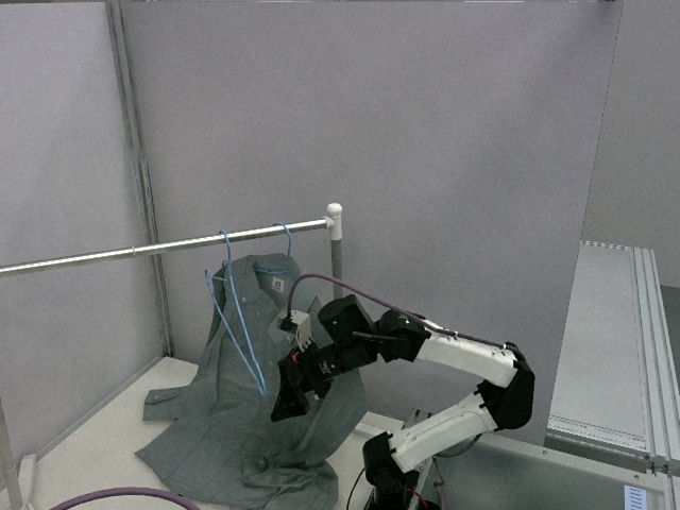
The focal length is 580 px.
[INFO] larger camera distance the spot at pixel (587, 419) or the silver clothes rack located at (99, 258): the spot at pixel (587, 419)
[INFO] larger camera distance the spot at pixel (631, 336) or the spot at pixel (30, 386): the spot at pixel (631, 336)
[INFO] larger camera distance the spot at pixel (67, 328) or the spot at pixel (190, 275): the spot at pixel (190, 275)
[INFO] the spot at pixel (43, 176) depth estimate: 1.2 m
